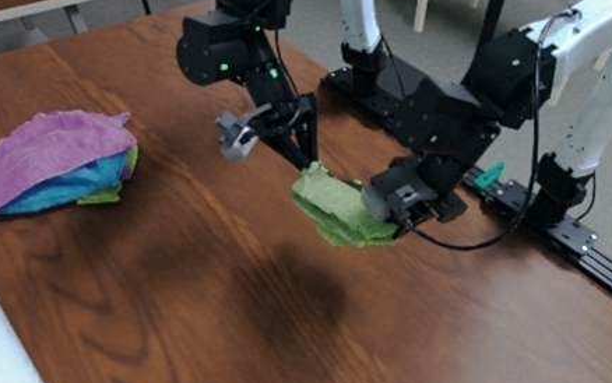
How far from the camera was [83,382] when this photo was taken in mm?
646

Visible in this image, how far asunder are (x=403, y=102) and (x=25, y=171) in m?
0.666

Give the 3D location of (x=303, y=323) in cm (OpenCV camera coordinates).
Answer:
(0.2, 20.6, 68.1)

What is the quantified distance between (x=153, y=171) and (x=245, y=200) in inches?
7.67

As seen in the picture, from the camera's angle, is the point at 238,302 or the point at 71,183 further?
the point at 71,183

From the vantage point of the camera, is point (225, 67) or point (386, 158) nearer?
point (225, 67)

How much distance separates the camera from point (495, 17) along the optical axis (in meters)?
0.677

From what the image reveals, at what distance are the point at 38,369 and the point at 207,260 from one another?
0.847 feet

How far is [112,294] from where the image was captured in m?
0.740

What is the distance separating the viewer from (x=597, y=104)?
1.860ft

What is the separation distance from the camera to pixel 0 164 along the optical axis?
2.821 ft

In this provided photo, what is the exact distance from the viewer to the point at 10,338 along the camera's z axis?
26.56 inches

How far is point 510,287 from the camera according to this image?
2.295ft

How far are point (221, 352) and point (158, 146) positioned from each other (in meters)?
0.485

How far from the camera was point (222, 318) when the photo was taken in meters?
0.698

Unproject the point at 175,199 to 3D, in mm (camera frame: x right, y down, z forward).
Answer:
(-228, 18, 874)

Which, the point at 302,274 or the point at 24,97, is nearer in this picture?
the point at 302,274
